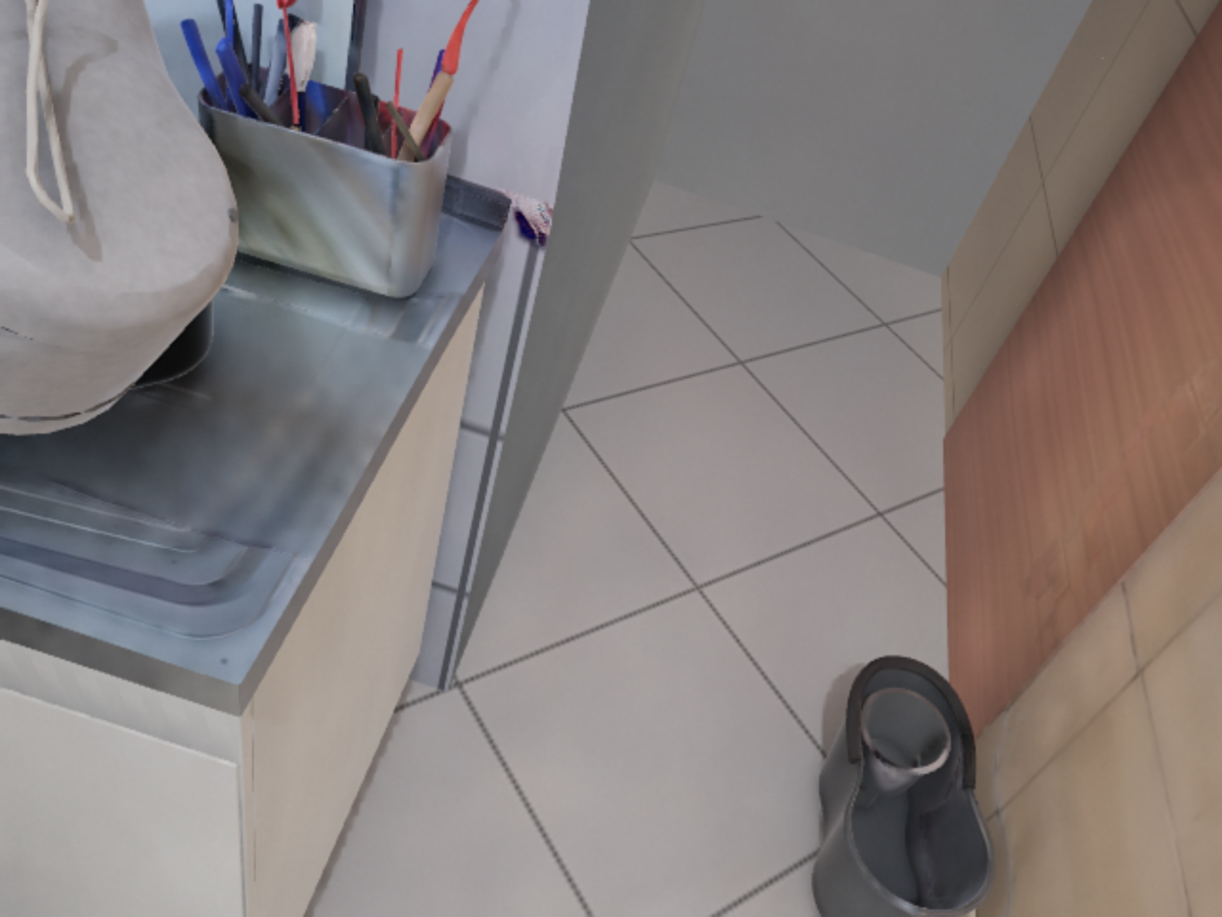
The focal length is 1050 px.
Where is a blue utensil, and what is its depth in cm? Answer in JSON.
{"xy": [193, 46], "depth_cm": 77.0}
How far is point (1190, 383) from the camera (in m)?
1.336
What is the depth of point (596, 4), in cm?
89.1
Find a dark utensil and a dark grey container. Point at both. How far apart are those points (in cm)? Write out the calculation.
Dark utensil: at (365, 109), depth: about 74.5 cm
Dark grey container: at (879, 782), depth: about 148.3 cm
Offset in the image plane: about 89.7 cm
Depth offset = 148.3 - 74.5 = 73.8 cm
Total distance = sqrt(offset in the image plane^2 + depth offset^2) = sqrt(89.7^2 + 73.8^2) = 116.2 cm
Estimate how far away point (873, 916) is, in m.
1.360
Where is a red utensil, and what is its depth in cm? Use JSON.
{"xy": [440, 83], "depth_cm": 79.2}
